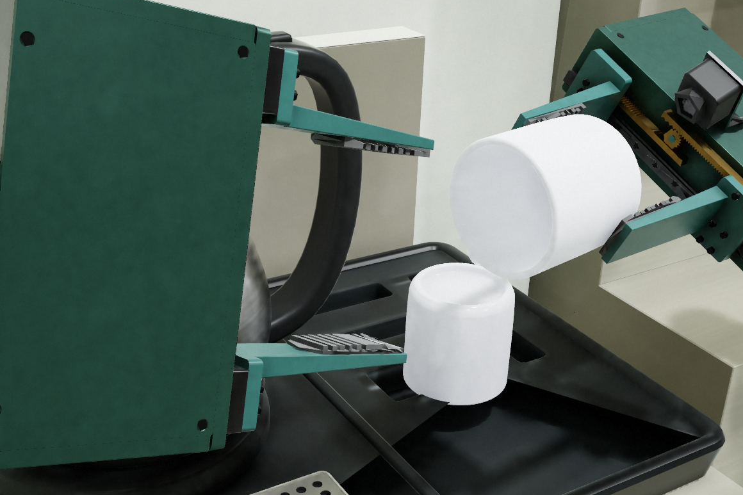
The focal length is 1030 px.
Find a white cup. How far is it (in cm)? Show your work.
Pixel: (538, 179)
Edge pixels: (454, 224), (637, 163)
Size in pixels = √((637 − 454)² + (224 − 163)²) = 193 px
Actual size ≈ 8.9 cm
Depth = focal length × actual size / size in pixels = 1030 × 8.9 / 193 = 47.5 cm
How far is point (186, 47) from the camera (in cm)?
33.6
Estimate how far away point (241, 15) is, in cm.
71.5
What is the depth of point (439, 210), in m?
0.894
